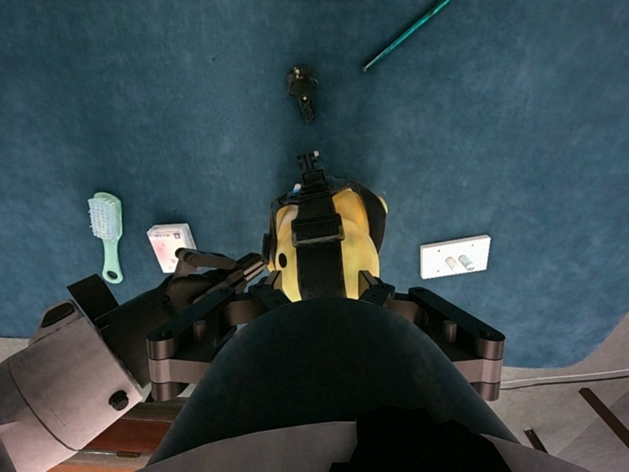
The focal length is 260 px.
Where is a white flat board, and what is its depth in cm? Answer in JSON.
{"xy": [441, 257], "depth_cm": 39.8}
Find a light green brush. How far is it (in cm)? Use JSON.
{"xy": [102, 220], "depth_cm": 36.3}
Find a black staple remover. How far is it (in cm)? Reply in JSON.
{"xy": [303, 88], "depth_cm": 27.1}
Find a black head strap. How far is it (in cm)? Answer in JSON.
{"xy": [327, 270], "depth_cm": 18.5}
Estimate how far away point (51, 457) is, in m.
0.17
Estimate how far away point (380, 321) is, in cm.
5.7
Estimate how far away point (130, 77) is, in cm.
29.4
